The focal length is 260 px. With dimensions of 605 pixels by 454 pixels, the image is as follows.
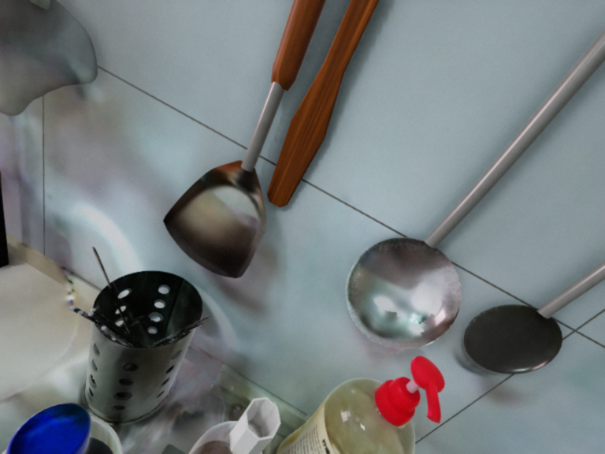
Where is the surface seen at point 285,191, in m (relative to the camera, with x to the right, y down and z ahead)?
(-0.017, -0.035, 0.256)

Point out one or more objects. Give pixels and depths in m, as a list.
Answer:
- hanging ladle (415, 303): 0.256 m
- metal spatula (228, 210): 0.263 m
- hanging wooden spatula (344, 46): 0.194 m
- hanging skimmer (522, 341): 0.254 m

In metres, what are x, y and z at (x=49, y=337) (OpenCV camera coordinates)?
(-0.337, 0.147, 0.345)

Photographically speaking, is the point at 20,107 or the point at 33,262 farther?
the point at 33,262

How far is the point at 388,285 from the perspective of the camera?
26.2 centimetres

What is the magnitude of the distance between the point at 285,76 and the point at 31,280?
1.587 feet

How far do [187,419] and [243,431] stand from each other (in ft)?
0.710

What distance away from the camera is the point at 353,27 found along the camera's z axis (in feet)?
0.618

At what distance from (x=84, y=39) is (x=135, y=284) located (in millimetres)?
252

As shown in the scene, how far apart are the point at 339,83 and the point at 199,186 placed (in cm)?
15.7

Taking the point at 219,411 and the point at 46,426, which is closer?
the point at 46,426

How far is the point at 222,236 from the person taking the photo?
0.259 metres

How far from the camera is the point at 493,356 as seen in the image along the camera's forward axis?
263 mm

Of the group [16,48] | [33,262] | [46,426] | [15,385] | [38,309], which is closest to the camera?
[46,426]

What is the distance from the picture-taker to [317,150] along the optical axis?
0.233 meters

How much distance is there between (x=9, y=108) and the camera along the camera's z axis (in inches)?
8.85

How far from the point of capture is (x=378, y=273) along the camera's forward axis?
26.0 centimetres

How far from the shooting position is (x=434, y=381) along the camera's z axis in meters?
0.217
